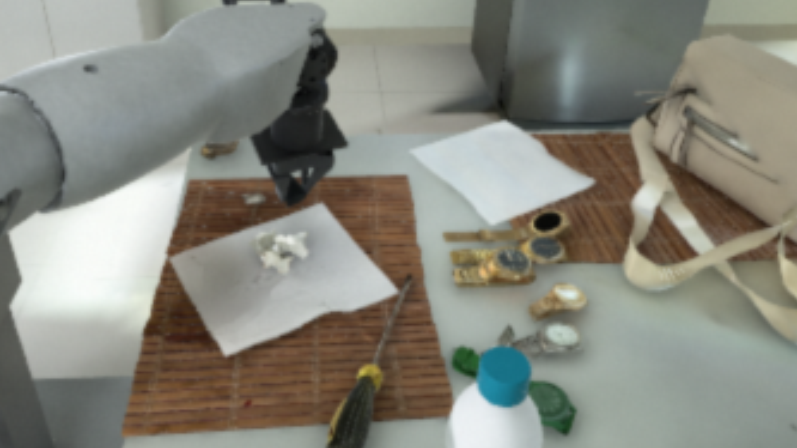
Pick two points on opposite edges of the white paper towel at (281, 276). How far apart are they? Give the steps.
Physical size: about 20.7 cm
Edge pixels: (196, 306), (358, 249)
Size in the image = sqrt((358 - 196)^2 + (306 - 249)^2) = 172 px
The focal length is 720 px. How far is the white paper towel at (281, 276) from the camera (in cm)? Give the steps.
Distance from the camera = focal length * physical size / size in the image = 720 * 20.7 / 172 = 86.7 cm
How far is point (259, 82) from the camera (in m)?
0.623
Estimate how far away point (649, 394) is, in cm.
72.7
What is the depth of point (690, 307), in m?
0.835
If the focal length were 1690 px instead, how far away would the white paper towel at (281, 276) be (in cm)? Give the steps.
Distance from the camera = focal length * physical size / size in the image = 1690 * 20.7 / 172 = 203.4 cm
